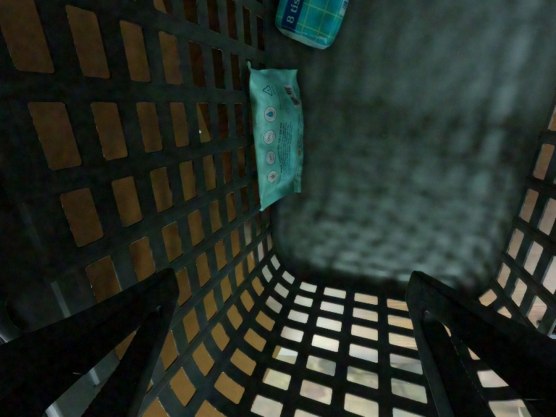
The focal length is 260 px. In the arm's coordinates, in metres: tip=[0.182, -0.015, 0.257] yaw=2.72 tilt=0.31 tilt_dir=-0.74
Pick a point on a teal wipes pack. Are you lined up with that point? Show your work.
Teal wipes pack: at (268, 91)
Where the gripper would land: (341, 173)
Gap right in the image: about -0.058 m
Gap up in the image: about 0.079 m
Image right, in the arm's axes = (cos(yaw), sin(yaw)) = (cos(2.72), sin(2.72)) = (-0.912, 0.409)
Image up, in the arm's axes = (-sin(yaw), cos(yaw)) = (-0.409, -0.912)
Move = gap right * image right + gap up * image up = -0.058 * (-0.912, 0.409) + 0.079 * (-0.409, -0.912) = (0.021, -0.096) m
New position = tip + move = (0.182, -0.015) + (0.021, -0.096) = (0.203, -0.111) m
Length of the move = sqrt(0.021^2 + (-0.096)^2) = 0.098 m
Lined up (within 0.02 m)? 0.098 >= 0.02, so no
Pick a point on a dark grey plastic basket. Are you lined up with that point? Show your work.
Dark grey plastic basket: at (412, 182)
Where the gripper would land: (341, 173)
Gap right in the image: about 0.070 m
Gap up in the image: about -0.005 m
Image right, in the arm's axes = (cos(yaw), sin(yaw)) = (cos(2.72), sin(2.72)) = (-0.912, 0.409)
Image up, in the arm's axes = (-sin(yaw), cos(yaw)) = (-0.409, -0.912)
Move = gap right * image right + gap up * image up = 0.070 * (-0.912, 0.409) + (-0.005) * (-0.409, -0.912) = (-0.062, 0.033) m
New position = tip + move = (0.182, -0.015) + (-0.062, 0.033) = (0.120, 0.018) m
Length of the move = sqrt((-0.062)^2 + 0.033^2) = 0.070 m
Lined up (within 0.02 m)? 0.070 >= 0.02, so no
